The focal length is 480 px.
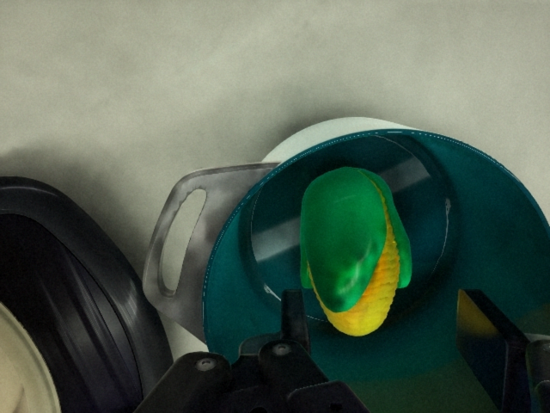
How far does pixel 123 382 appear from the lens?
24.5 cm

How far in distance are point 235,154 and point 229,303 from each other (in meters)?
0.070

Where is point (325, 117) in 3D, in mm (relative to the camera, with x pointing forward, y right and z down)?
(214, 23, -40)

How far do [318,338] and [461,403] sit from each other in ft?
0.245

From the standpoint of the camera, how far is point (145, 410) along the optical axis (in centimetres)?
9.6

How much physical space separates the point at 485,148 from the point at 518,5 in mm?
61

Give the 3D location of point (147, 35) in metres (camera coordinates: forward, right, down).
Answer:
(0.207, -0.056, -0.074)

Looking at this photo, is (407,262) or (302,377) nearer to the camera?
(302,377)

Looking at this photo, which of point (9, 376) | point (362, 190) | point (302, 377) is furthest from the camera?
point (9, 376)

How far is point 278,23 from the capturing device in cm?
20.5

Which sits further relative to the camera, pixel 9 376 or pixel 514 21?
pixel 9 376

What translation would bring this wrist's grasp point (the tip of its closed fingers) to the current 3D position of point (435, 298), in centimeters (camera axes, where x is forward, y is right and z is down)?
(6.1, 4.1, 0.7)

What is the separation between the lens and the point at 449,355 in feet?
0.635

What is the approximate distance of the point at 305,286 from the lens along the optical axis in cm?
21.5

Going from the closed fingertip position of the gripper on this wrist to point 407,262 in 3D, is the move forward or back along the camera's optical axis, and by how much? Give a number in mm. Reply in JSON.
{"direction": "forward", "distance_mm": 33}

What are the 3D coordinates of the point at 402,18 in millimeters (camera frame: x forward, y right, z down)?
(204, 55, -80)

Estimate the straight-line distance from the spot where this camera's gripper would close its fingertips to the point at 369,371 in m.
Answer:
0.055

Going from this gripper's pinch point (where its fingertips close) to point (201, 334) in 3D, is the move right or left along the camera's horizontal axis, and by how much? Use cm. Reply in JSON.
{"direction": "left", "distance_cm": 5.9}

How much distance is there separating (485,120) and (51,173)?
7.90 inches

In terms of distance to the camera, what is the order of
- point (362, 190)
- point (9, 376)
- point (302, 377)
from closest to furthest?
point (302, 377), point (362, 190), point (9, 376)

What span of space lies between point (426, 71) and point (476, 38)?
2.5 cm

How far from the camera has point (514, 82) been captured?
0.209m

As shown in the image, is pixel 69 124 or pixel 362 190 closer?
pixel 362 190

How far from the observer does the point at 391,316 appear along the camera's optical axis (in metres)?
0.236

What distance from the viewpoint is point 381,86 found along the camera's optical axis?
211 millimetres

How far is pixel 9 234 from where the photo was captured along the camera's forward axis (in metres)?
0.227

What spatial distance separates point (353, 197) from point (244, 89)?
0.235ft
